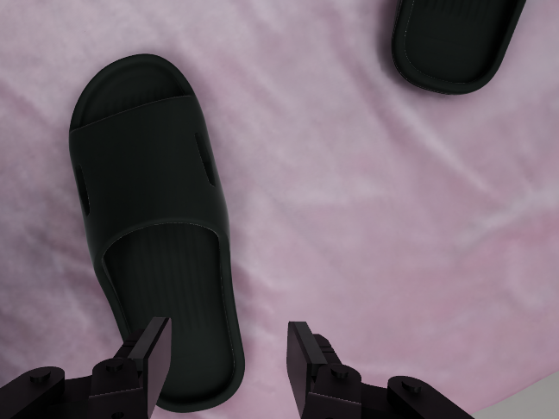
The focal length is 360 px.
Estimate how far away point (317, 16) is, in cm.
29.4
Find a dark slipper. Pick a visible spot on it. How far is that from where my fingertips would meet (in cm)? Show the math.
Where the fingertips would meet: at (229, 346), depth ≈ 14.6 cm
Dark slipper: at (128, 182), depth ≈ 23.5 cm
Ahead = object depth - fingertip depth = 23.5 - 14.6 = 8.9 cm
Right of the fingertips ≈ -6.7 cm
Down from the fingertips ≈ -7.2 cm
Total distance = √(ahead² + right² + down²) = √(8.9² + (-6.7)² + (-7.2)²) = 13.3 cm
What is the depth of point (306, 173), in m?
0.296
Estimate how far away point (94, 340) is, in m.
0.298
